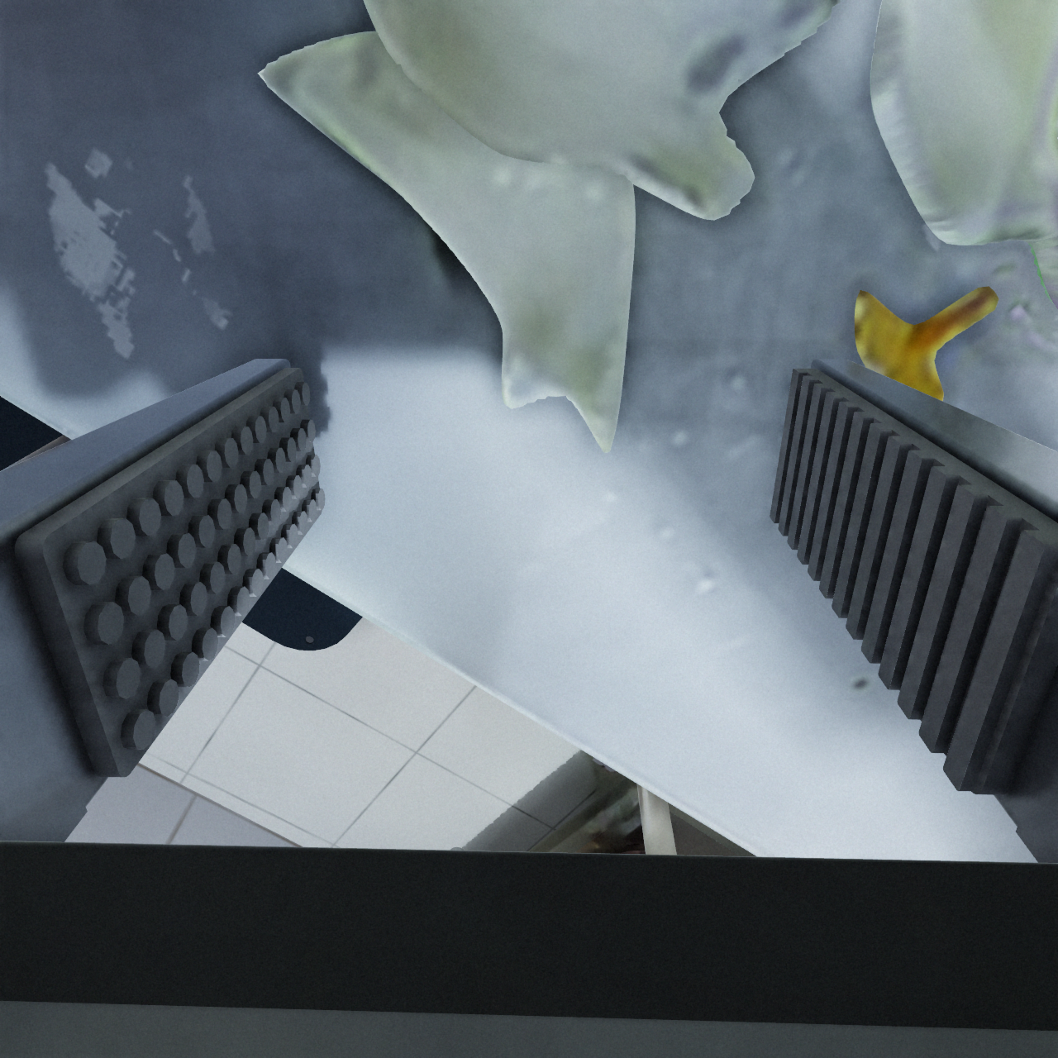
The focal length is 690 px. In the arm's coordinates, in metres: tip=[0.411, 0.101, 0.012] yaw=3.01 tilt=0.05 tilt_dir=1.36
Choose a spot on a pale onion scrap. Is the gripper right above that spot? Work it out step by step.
Pale onion scrap: at (483, 143)
Spot straight below the gripper: (548, 394)
Gap right in the image ≈ -0.008 m
Gap up in the image ≈ 0.037 m
Image right, in the arm's axes = (cos(yaw), sin(yaw)) = (cos(3.01), sin(3.01)) = (-0.991, 0.131)
Image up, in the arm's axes = (-sin(yaw), cos(yaw)) = (-0.131, -0.991)
Move = gap right × image right + gap up × image up = -0.008 × (-0.991, 0.131) + 0.037 × (-0.131, -0.991) = (0.003, -0.038) m
Goal = tip + move = (0.411, 0.101) + (0.003, -0.038) = (0.414, 0.063) m
Length of the move = √(0.003² + (-0.038)²) = 0.038 m
Lined up (within 0.02 m)? 0.038 ≥ 0.02, so no
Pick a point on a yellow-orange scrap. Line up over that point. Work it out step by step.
Yellow-orange scrap: at (903, 340)
Spot straight below the gripper: (548, 394)
Gap right in the image ≈ 0.056 m
Gap up in the image ≈ 0.009 m
Image right, in the arm's axes = (cos(yaw), sin(yaw)) = (cos(3.01), sin(3.01)) = (-0.991, 0.131)
Image up, in the arm's axes = (-sin(yaw), cos(yaw)) = (-0.131, -0.991)
Move = gap right × image right + gap up × image up = 0.056 × (-0.991, 0.131) + 0.009 × (-0.131, -0.991) = (-0.057, -0.002) m
Goal = tip + move = (0.411, 0.101) + (-0.057, -0.002) = (0.354, 0.099) m
Length of the move = √((-0.057)² + (-0.002)²) = 0.057 m
Lined up before the move (within 0.02 m)? 0.057 ≥ 0.02, so no
